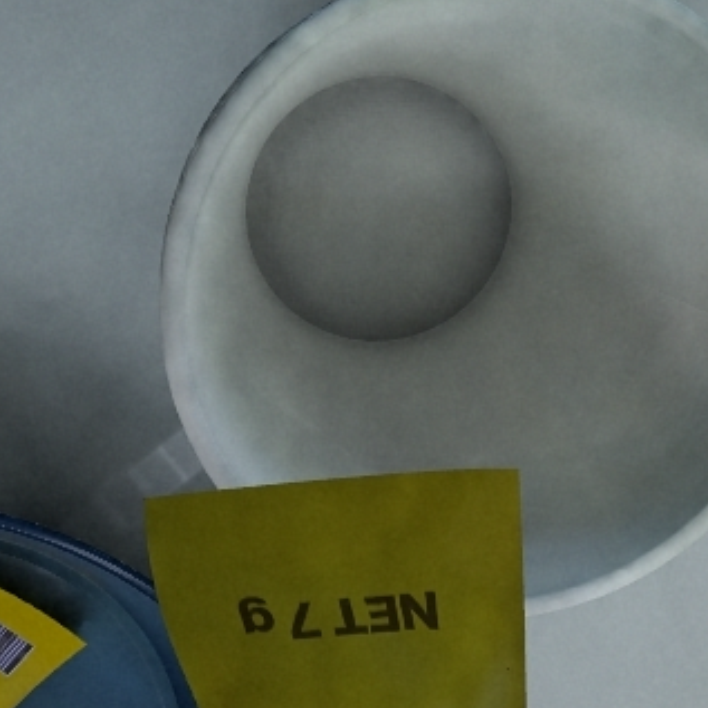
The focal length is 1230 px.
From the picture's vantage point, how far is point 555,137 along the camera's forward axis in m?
0.231

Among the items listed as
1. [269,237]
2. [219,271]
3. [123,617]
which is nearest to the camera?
[219,271]

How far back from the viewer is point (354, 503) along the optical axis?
0.411ft

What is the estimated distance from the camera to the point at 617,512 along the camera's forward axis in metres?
0.182

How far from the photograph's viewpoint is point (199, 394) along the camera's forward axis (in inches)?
6.28

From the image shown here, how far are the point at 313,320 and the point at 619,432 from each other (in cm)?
9.0

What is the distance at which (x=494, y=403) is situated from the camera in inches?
9.03

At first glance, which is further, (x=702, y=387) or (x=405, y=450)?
(x=405, y=450)

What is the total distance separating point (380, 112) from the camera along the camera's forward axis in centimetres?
26.0

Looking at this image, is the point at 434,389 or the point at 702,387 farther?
the point at 434,389

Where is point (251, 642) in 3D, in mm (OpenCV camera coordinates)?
(-10, 28, 122)

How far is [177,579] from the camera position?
124 millimetres

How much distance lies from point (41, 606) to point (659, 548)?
0.574ft

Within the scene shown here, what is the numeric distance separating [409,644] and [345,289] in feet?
0.496

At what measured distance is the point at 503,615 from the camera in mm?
125

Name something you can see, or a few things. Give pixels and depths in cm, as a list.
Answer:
- paper cup [485, 175]: 26.6 cm
- mustard packet [318, 695]: 12.0 cm

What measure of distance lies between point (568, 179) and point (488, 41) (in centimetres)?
4.4

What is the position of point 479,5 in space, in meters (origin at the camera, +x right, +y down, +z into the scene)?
(0.018, -0.049, 0.170)
